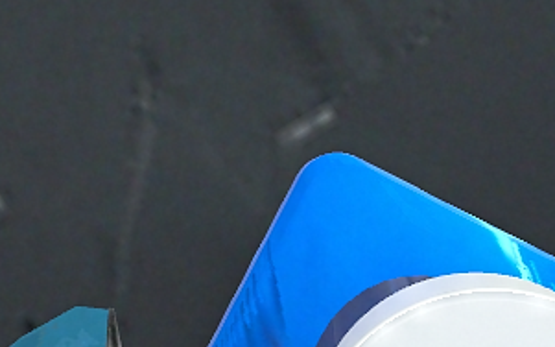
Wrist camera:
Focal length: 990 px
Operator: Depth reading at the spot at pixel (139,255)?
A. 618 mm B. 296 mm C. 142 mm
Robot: B. 296 mm
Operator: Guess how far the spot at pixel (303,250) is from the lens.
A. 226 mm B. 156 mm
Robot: B. 156 mm
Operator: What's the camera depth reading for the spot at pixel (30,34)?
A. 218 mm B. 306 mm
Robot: B. 306 mm
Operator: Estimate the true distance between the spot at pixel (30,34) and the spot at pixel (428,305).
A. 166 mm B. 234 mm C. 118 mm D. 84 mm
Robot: B. 234 mm
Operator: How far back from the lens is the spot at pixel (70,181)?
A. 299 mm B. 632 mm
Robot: A. 299 mm
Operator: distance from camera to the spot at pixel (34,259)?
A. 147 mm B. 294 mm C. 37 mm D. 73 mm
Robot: B. 294 mm
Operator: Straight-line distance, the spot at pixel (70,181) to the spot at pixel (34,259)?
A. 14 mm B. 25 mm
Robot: B. 25 mm
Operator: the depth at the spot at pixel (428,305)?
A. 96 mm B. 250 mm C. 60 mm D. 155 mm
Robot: A. 96 mm
